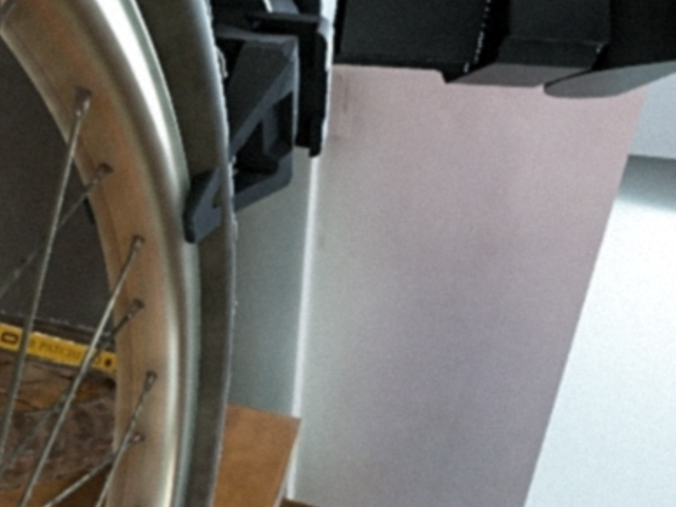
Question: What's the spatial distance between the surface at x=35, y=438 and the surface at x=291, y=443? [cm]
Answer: Roughly 30.3 cm

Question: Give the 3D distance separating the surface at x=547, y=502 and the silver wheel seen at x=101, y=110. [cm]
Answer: Roughly 171.9 cm

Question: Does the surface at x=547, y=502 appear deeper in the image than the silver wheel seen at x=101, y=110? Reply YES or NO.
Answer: YES

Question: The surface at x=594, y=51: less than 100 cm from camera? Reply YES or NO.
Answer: YES

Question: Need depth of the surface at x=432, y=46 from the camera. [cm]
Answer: Roughly 40.5 cm

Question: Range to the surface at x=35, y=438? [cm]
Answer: Roughly 36.1 cm

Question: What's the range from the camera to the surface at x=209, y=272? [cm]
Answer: Roughly 24.3 cm

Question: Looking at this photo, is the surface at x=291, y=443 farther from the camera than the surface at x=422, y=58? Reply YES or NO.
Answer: YES

